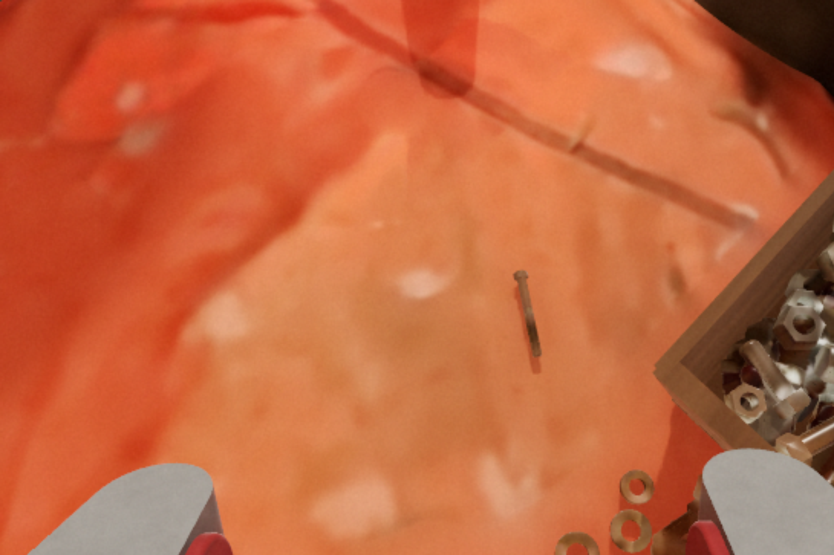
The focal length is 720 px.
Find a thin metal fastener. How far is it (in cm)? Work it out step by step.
Location: (519, 279)
Opposite edges: (519, 270), (540, 355)
Apparent size = sqrt((540 - 519)**2 + (355 - 270)**2) = 88 px
Actual size ~ 2.8 cm
Distance = focal length * actual size / apparent size = 720 * 2.8 / 88 = 22.9 cm
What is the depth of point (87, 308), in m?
0.231
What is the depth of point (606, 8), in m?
0.264
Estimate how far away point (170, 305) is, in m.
0.232
